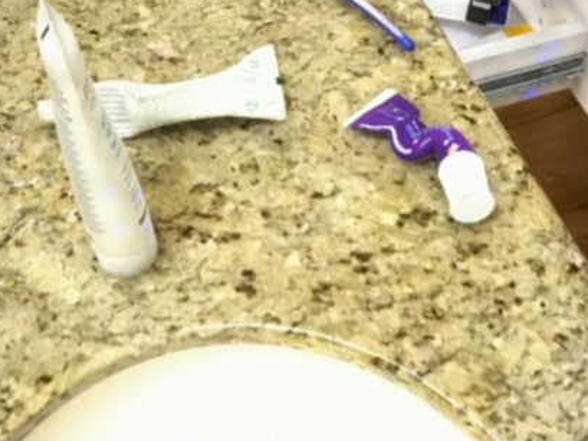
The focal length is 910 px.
* **line length the purple tube seen at x=386, y=107 to pixel x=283, y=265:** 15 cm.
* **viewer distance to the crumpled white toothpaste tube seen at x=209, y=95:** 62 cm.
* **distance between pixel x=5, y=109 and pixel x=55, y=30:** 25 cm.
* **lens-to-pixel x=5, y=109 distance:** 67 cm.
* **camera range to pixel x=283, y=265:** 57 cm.
* **closer one (pixel x=49, y=229, pixel x=55, y=30):** Pixel x=55, y=30.
* **the purple tube seen at x=386, y=107 depth:** 65 cm.
